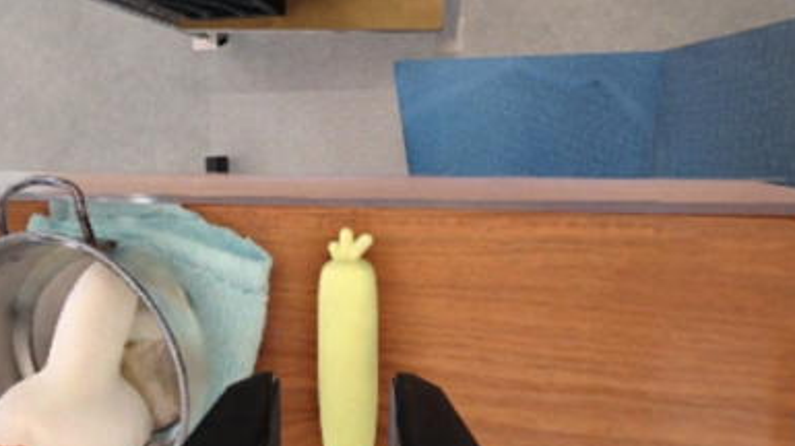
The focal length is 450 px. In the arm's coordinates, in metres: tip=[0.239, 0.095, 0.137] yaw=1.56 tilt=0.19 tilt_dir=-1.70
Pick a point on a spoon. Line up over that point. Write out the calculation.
Spoon: pixel (341, 432)
Spot straight below the gripper: (367, 331)
Gap right in the image ≈ -0.009 m
Gap up in the image ≈ -0.037 m
Image right, in the arm's axes = (cos(yaw), sin(yaw)) = (cos(1.56), sin(1.56)) = (0.011, 1.000)
Image up, in the arm's axes = (-sin(yaw), cos(yaw)) = (-1.000, 0.011)
Move = gap right × image right + gap up × image up = -0.009 × (0.011, 1.000) + (-0.037) × (-1.000, 0.011) = (0.037, -0.009) m
Target = tip + move = (0.239, 0.095) + (0.037, -0.009) = (0.276, 0.086) m
Length of the move = √(0.037² + (-0.009)²) = 0.038 m
Lined up already (within 0.02 m)? 0.038 ≥ 0.02, so no
